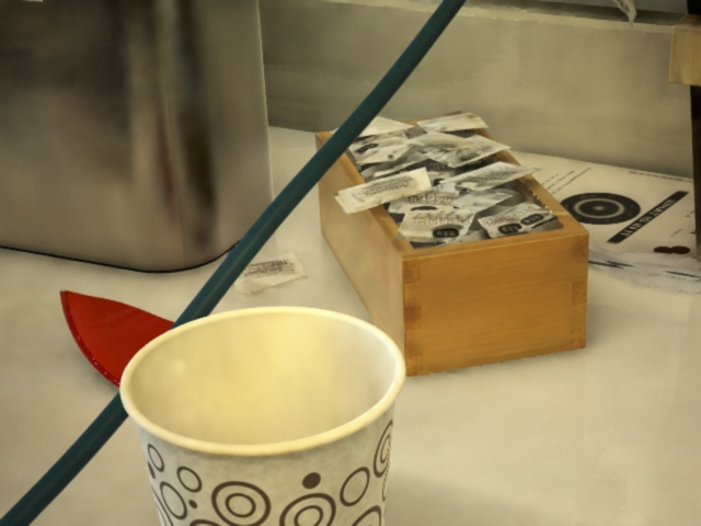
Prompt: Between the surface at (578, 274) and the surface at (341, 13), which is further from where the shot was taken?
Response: surface at (341, 13)

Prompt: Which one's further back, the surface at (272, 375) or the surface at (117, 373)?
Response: surface at (117, 373)

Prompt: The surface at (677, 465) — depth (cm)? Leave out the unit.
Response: 58.9

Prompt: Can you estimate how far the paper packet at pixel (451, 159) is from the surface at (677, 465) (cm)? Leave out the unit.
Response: 20.6

